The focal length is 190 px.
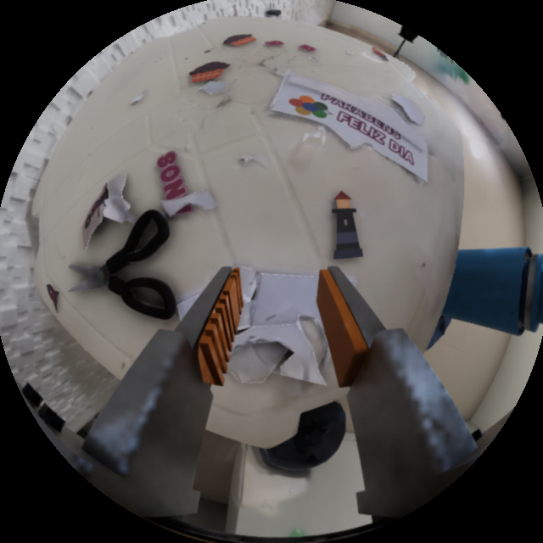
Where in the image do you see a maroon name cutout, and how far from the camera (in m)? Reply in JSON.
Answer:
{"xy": [171, 186], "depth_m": 0.131}

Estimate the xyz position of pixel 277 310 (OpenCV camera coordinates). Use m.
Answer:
(0.004, 0.028, 0.133)

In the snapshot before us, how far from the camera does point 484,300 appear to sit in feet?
0.604

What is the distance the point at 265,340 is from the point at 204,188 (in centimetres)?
12.1

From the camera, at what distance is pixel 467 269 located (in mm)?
236

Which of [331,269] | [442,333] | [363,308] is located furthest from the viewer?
[442,333]

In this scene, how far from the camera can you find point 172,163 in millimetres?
130

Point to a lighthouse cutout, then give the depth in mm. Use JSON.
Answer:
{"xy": [345, 250], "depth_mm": 135}

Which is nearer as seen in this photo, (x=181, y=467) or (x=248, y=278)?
(x=181, y=467)

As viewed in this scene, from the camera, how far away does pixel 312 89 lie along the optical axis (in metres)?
0.130

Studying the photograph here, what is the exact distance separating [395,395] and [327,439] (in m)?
0.886

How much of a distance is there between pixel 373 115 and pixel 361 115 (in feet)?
0.049

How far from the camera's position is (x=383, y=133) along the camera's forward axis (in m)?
0.134

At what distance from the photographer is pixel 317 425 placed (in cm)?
58.2

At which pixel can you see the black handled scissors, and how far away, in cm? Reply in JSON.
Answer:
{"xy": [122, 286], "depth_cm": 12.3}

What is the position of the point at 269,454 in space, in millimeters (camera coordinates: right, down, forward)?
(-9, 751, 535)

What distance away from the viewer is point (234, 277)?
61 mm

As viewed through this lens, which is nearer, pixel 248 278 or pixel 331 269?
pixel 331 269

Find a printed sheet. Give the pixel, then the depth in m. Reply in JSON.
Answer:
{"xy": [355, 135], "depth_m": 0.133}

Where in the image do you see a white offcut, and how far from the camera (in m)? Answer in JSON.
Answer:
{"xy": [411, 108], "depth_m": 0.132}

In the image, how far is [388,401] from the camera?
0.022 meters

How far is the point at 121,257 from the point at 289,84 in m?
0.229
